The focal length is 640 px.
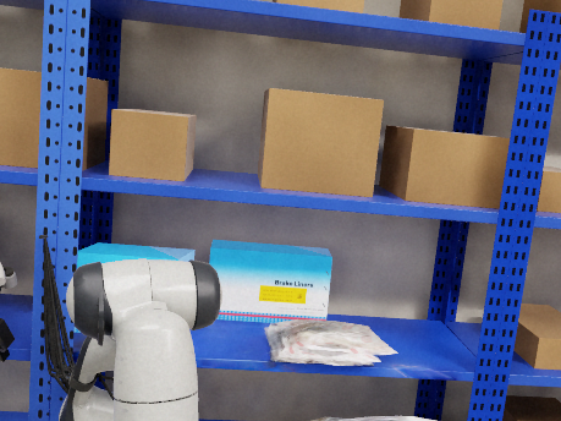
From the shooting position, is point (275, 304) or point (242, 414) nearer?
point (275, 304)

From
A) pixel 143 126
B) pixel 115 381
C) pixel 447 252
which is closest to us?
pixel 115 381

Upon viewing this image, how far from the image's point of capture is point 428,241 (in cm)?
193.3

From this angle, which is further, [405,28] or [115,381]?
[405,28]

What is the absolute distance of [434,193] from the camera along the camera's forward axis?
151.0 centimetres

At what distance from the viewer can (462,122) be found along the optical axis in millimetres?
1824

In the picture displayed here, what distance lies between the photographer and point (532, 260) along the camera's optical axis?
196.4cm

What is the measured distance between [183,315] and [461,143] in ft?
2.816

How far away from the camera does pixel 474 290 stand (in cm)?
196.8

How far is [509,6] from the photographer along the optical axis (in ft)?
6.028

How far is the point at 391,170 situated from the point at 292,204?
0.360m

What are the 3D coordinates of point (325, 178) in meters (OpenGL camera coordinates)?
(0.106, 0.075, -1.499)

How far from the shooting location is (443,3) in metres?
1.433

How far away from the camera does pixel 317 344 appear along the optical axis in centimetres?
150.2

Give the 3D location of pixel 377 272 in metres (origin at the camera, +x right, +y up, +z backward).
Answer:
(0.294, -0.187, -1.938)

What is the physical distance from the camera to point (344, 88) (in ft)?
6.054

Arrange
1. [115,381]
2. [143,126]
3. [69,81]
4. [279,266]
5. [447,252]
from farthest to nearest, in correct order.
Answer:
[447,252] → [279,266] → [143,126] → [69,81] → [115,381]

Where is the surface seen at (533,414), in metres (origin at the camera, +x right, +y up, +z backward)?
(0.727, -0.585, -1.804)

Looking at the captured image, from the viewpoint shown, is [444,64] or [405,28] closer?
[405,28]

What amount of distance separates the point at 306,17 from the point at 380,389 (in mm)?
1186

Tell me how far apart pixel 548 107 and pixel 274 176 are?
0.637m

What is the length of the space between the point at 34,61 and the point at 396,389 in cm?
142.6

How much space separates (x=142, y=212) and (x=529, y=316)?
1129 mm
